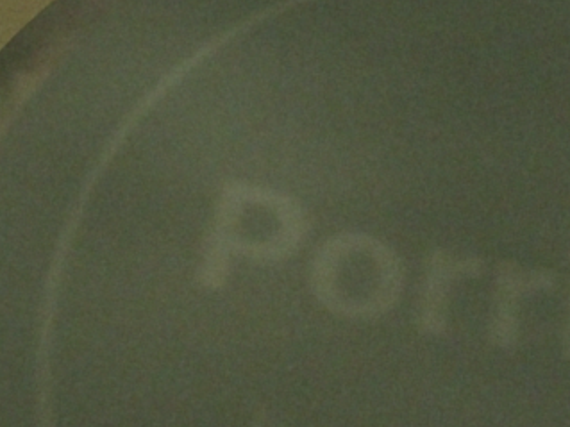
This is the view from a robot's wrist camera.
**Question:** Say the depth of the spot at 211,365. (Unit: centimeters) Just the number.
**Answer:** 9

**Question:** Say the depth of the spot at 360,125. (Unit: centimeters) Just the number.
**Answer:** 10

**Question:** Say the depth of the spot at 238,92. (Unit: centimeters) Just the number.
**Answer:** 10

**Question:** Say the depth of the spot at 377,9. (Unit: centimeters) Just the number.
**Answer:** 11

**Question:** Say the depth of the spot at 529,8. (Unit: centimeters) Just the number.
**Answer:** 11

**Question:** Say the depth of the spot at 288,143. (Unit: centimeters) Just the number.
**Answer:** 10

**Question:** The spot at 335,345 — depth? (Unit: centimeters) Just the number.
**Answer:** 9

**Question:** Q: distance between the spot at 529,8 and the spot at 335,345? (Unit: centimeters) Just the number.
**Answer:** 3

